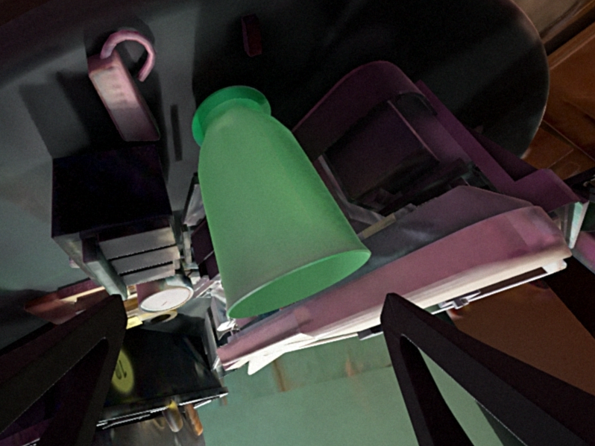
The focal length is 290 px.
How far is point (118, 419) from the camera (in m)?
0.36
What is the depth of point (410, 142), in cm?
18.4
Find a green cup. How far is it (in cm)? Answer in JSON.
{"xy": [288, 240], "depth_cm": 12.6}
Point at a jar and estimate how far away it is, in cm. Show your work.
Pixel: (150, 289)
Edges: (138, 300), (189, 288)
Span in pixels = √((189 − 138)² + (300 − 288)²) = 52 px
True span ≈ 4.9 cm
Distance from the camera = focal length × true span ÷ span in pixels = 290 × 4.9 ÷ 52 = 27.3 cm
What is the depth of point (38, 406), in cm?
31.8
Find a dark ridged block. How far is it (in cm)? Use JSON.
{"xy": [126, 209], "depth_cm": 17.0}
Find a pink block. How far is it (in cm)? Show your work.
Pixel: (104, 78)
Edges: (120, 30), (125, 140)
Span in pixels = √((125 − 120)² + (140 − 30)²) = 110 px
True span ≈ 5.6 cm
Distance from the camera = focal length × true span ÷ span in pixels = 290 × 5.6 ÷ 110 = 14.8 cm
